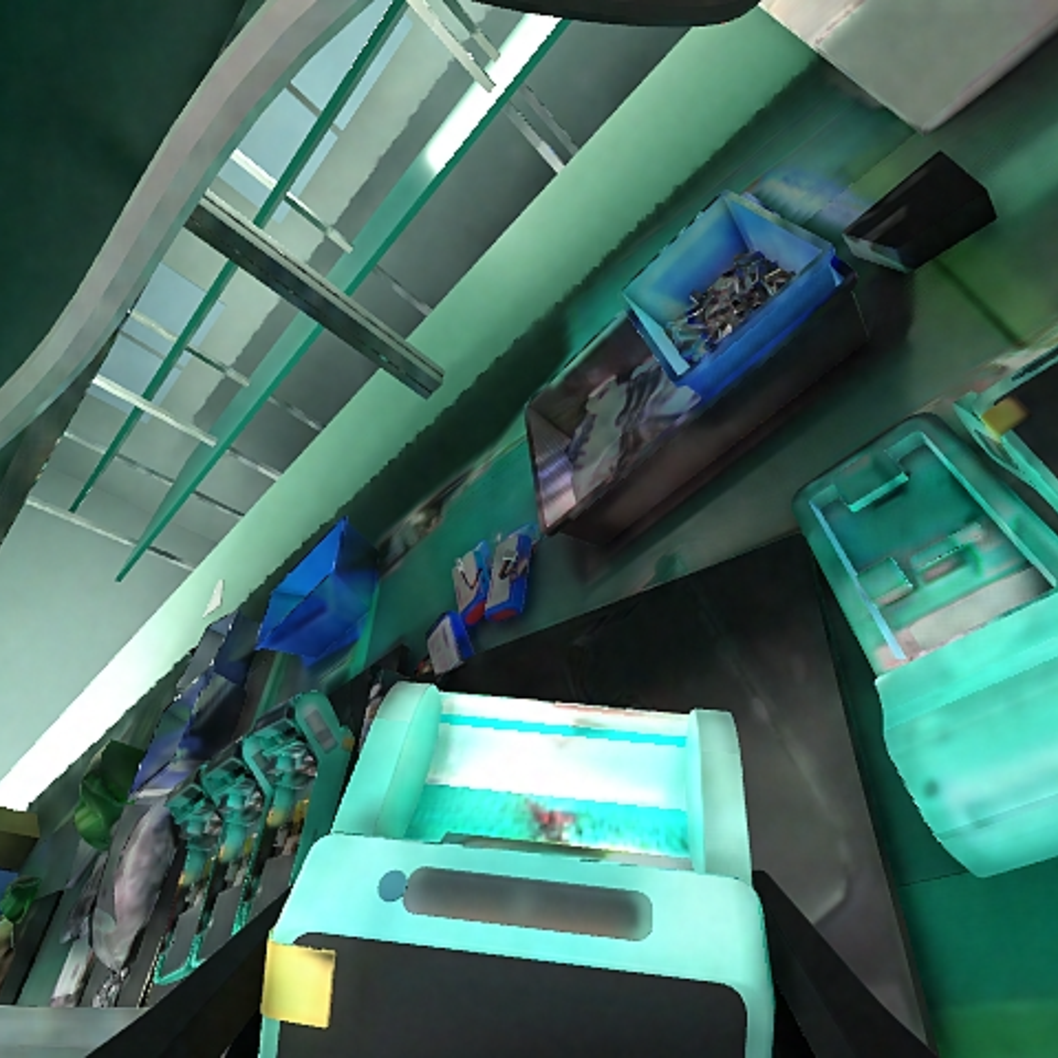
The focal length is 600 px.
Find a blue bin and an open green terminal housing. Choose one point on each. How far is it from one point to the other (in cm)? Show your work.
Blue bin: pixel (342, 578), depth ≈ 63.8 cm
Open green terminal housing: pixel (245, 794), depth ≈ 56.3 cm
Gap in the image plane ≈ 20.7 cm
Depth gap = 63.8 - 56.3 = 7.5 cm
Total distance = sqrt(gap in the image plane^2 + depth gap^2) = sqrt(20.7^2 + 7.5^2) = 22.0 cm
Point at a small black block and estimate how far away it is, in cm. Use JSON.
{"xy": [926, 232], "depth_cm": 33.1}
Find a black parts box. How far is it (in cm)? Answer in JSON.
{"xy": [836, 325], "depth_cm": 32.9}
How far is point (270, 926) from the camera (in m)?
0.094
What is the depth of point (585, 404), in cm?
50.2
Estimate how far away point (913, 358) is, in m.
0.320
